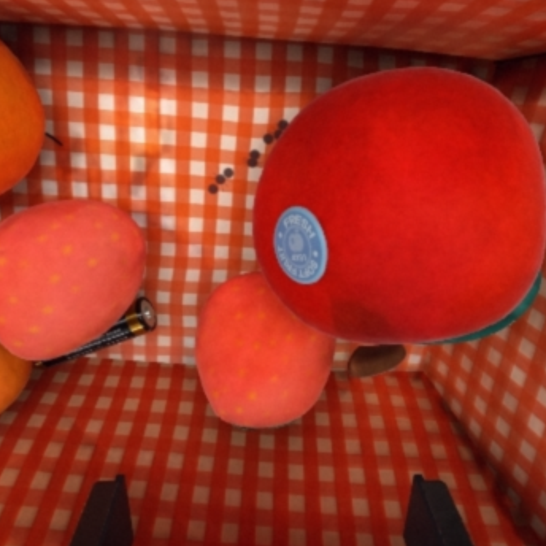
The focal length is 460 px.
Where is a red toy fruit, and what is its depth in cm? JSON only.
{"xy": [413, 164], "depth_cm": 9.9}
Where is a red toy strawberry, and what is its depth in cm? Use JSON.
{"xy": [64, 284], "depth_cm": 13.3}
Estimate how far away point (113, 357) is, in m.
0.195
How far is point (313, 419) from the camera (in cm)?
17.7
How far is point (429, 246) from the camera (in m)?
0.098
